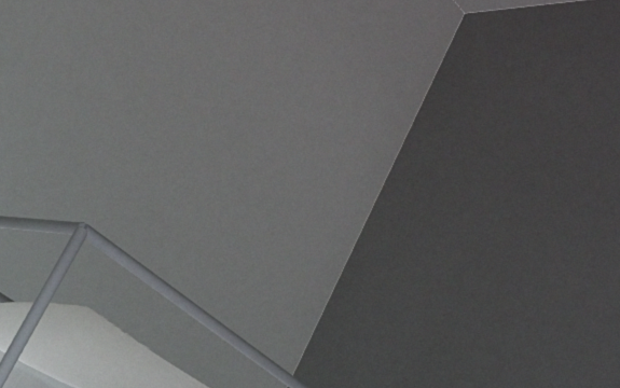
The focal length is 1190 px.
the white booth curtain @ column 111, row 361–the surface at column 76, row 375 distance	0.6 feet
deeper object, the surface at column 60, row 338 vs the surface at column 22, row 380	the surface at column 22, row 380
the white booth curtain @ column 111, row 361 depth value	7.7 feet
